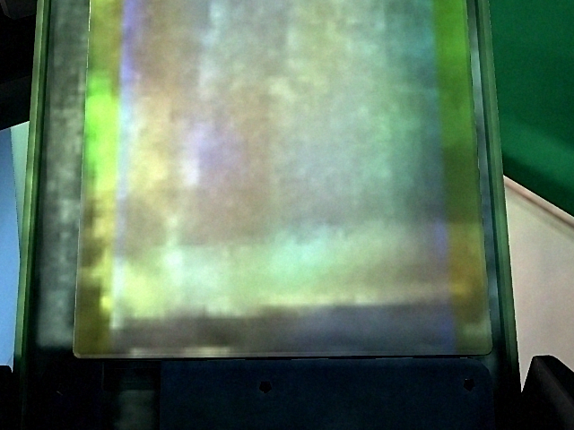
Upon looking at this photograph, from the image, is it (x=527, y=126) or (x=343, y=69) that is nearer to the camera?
(x=343, y=69)

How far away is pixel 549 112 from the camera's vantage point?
0.298 metres

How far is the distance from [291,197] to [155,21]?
40 mm

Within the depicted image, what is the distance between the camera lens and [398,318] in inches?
4.73

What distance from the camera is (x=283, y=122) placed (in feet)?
0.418

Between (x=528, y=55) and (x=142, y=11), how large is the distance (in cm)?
23.1

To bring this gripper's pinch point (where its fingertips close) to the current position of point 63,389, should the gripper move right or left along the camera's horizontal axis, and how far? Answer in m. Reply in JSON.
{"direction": "left", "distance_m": 0.033}

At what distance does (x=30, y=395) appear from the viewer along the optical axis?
0.393 ft

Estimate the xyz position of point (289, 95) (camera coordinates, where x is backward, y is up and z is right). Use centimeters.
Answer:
(-12.9, 2.0, 0.0)

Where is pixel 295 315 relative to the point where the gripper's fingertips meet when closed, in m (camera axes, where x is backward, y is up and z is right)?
(0.000, 0.011, 0.004)

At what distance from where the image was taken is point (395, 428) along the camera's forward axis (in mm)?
116

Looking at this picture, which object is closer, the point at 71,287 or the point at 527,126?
the point at 71,287

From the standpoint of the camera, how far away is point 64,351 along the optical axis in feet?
0.399

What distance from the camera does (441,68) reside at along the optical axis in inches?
5.12

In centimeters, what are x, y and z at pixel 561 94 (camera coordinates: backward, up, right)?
(-29.7, 4.7, 10.7)

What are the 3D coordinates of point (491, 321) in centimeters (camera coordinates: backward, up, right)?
(-12.3, -1.7, 3.3)

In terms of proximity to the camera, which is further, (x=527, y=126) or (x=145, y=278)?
(x=527, y=126)

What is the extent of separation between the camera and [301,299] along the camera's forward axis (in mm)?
121

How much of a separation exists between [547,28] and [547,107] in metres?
0.041

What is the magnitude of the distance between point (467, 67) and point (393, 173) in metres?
0.023

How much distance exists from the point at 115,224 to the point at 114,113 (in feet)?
0.063

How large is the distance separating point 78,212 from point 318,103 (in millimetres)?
45

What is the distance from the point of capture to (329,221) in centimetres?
12.4

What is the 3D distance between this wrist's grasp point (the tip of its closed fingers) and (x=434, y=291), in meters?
0.031
